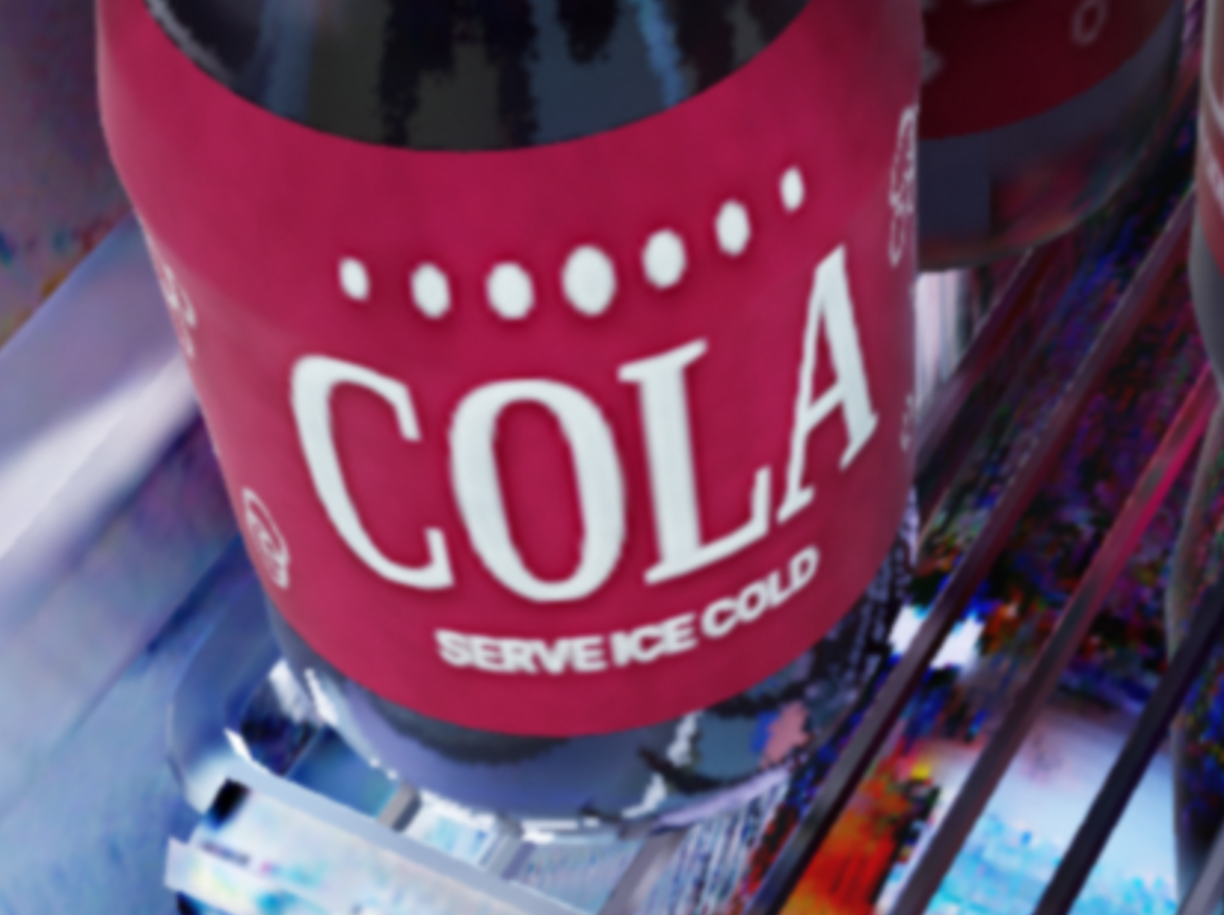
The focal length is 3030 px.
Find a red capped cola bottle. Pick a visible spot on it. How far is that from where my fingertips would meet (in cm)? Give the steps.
Where the fingertips would meet: pixel (1024, 886), depth ≈ 11.0 cm
Red capped cola bottle: pixel (644, 267), depth ≈ 17.4 cm
Ahead = object depth - fingertip depth = 17.4 - 11.0 = 6.4 cm
Right of the fingertips ≈ -2.2 cm
Down from the fingertips ≈ -2.6 cm
Total distance = √(ahead² + right² + down²) = √(6.4² + (-2.2)² + (-2.6)²) = 7.2 cm
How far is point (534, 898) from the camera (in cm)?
22.0
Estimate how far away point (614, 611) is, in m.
0.20
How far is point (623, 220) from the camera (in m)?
0.17
